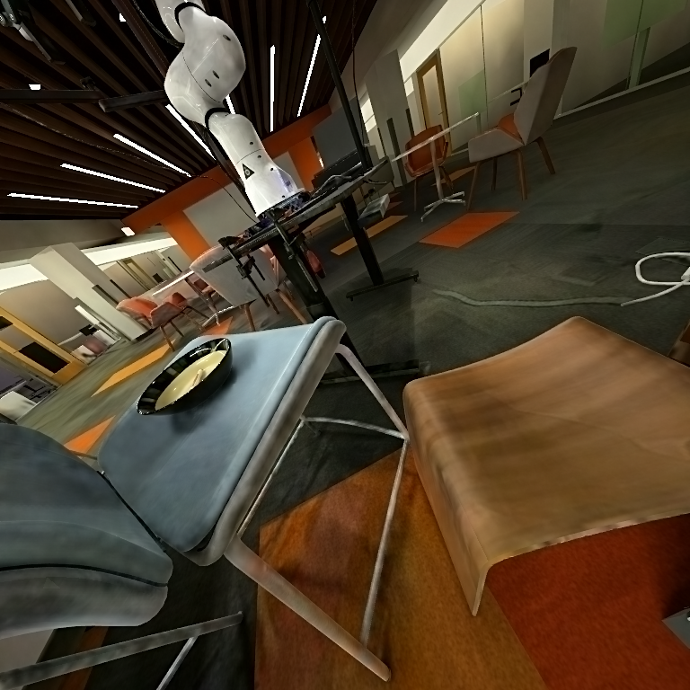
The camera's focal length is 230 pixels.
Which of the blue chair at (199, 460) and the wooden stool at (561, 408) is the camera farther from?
the wooden stool

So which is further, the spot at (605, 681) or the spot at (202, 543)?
the spot at (605, 681)

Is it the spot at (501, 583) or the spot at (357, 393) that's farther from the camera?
the spot at (357, 393)

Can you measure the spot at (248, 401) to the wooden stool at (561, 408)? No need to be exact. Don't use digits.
fifty-four centimetres

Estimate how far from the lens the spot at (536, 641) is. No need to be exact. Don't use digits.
forty-four centimetres

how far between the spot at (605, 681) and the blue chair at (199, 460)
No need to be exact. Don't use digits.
seventy-seven centimetres

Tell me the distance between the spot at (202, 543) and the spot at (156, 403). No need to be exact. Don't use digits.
thirty-two centimetres

